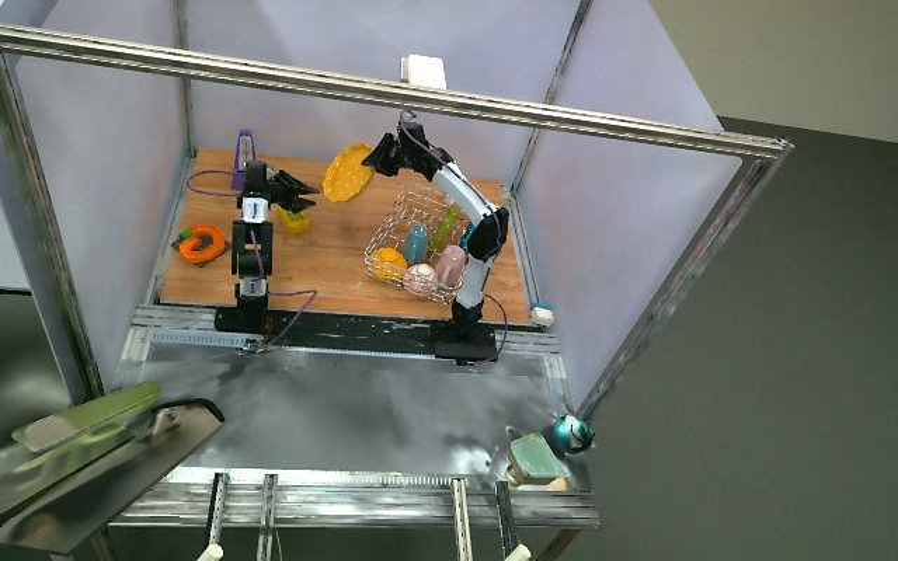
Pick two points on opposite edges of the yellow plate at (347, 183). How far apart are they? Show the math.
Physical span ≈ 19.5 cm
Opposite edges: (331, 201), (370, 146)
Apparent span = √((370 − 331)² + (201 − 146)²) = 67 px
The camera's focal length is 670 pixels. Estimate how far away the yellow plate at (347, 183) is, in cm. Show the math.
Depth = focal length × physical span / apparent span = 670 × 19.5 / 67 = 195.0 cm
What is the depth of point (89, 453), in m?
1.521
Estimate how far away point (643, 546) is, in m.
2.540
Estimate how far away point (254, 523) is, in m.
1.563
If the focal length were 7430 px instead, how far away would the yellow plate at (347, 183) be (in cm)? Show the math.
Depth = focal length × physical span / apparent span = 7430 × 19.5 / 67 = 2162.5 cm
